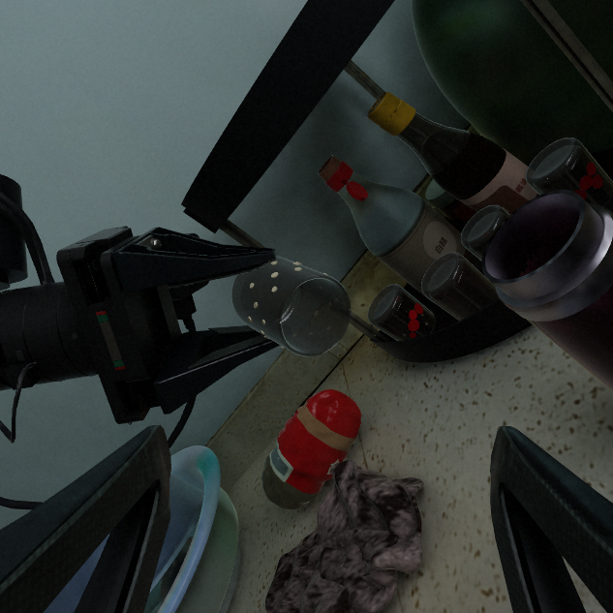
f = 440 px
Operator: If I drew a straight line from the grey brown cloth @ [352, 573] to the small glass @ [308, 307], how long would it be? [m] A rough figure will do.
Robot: 0.28m
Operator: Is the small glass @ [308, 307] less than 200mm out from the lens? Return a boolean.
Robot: false
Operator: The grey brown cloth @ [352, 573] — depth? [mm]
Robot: 406mm
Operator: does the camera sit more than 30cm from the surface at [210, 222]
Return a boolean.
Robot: true
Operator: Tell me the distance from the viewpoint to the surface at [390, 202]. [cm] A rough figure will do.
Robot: 47cm
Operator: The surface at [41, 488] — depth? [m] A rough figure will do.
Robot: 0.78m
